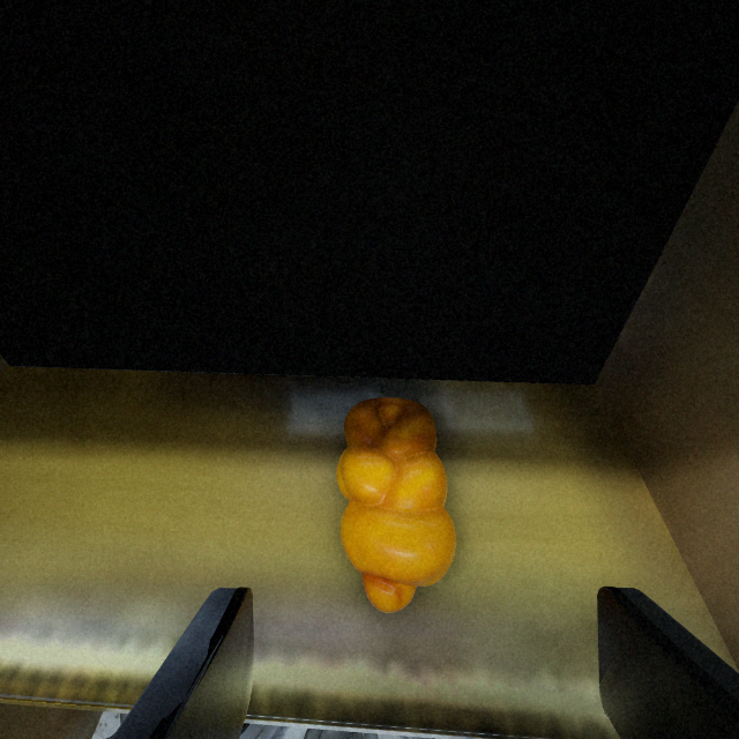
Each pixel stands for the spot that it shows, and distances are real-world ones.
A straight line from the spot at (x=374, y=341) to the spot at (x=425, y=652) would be 12.0cm long.
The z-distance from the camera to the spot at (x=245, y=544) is 14.0cm.
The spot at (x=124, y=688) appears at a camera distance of 11.1cm.
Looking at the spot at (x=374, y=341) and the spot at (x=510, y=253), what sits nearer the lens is the spot at (x=510, y=253).
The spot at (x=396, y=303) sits 17.3cm from the camera.
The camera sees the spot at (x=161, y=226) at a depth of 15.6cm.
